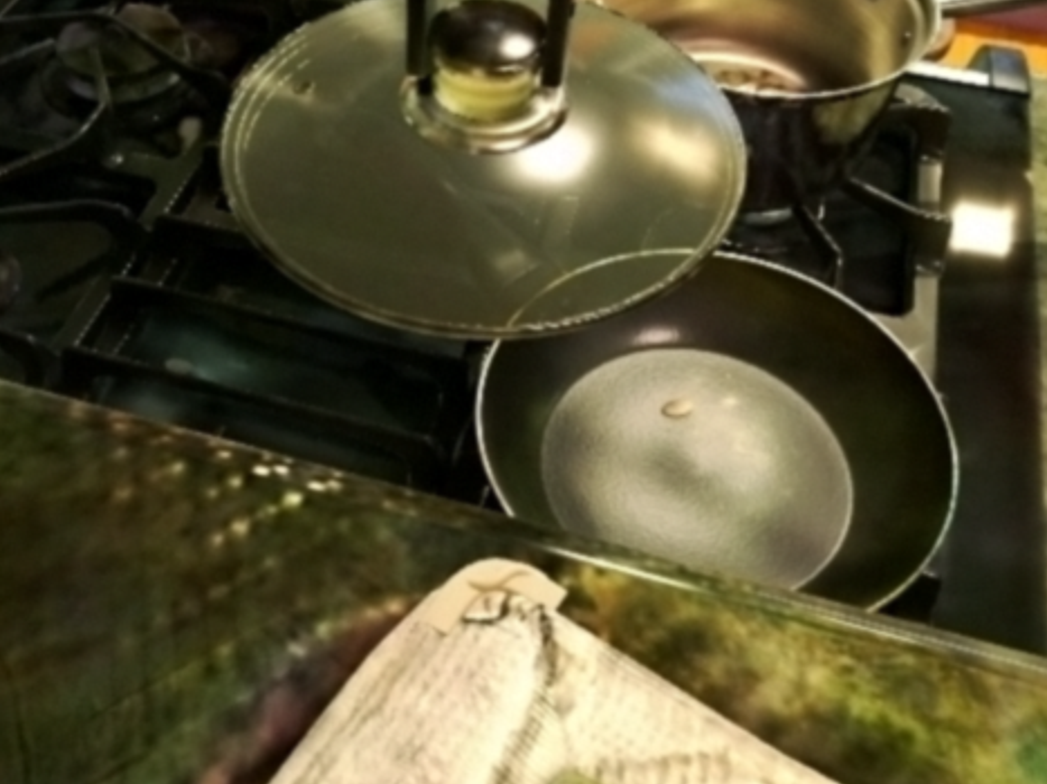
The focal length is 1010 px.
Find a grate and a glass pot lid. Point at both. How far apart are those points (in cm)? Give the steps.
Grate: pixel (95, 155), depth ≈ 62.9 cm
Glass pot lid: pixel (492, 209), depth ≈ 33.3 cm
Difference in the image plane ≈ 24.9 cm
Depth difference = 62.9 − 33.3 = 29.6 cm
Distance = √(difference in the image plane² + depth difference²) = √(24.9² + 29.6²) = 38.7 cm
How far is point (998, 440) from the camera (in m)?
0.545
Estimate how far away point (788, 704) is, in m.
0.287
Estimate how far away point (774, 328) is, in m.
0.494
